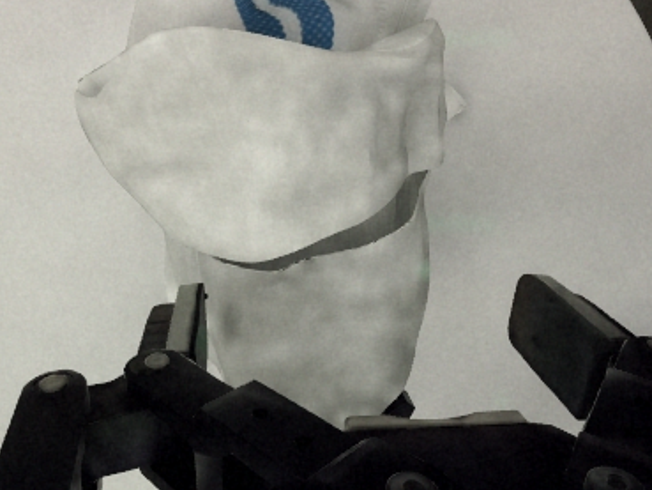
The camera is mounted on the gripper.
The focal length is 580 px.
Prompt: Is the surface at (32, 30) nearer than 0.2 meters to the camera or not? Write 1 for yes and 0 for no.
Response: 0

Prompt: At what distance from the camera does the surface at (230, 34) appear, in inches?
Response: The surface at (230, 34) sits about 5.6 inches away.

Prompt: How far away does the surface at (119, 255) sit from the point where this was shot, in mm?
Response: Its depth is about 432 millimeters.

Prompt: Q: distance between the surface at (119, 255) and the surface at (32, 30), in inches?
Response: About 6.5 inches apart.

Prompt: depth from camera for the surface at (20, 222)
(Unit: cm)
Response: 41.1 centimeters.

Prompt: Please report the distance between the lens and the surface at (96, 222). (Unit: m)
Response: About 0.420 meters.

